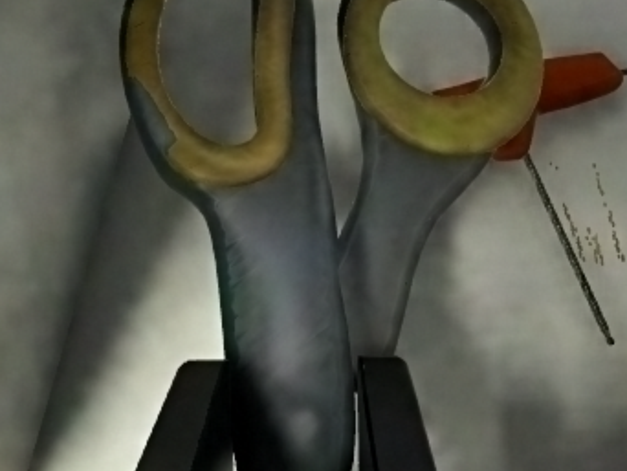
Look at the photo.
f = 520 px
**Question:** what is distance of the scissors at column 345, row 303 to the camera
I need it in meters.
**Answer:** 0.086 m

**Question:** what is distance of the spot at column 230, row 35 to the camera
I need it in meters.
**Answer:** 0.191 m

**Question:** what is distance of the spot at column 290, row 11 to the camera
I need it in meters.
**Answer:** 0.101 m

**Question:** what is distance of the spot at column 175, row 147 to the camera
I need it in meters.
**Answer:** 0.091 m

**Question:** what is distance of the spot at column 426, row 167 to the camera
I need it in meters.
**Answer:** 0.093 m

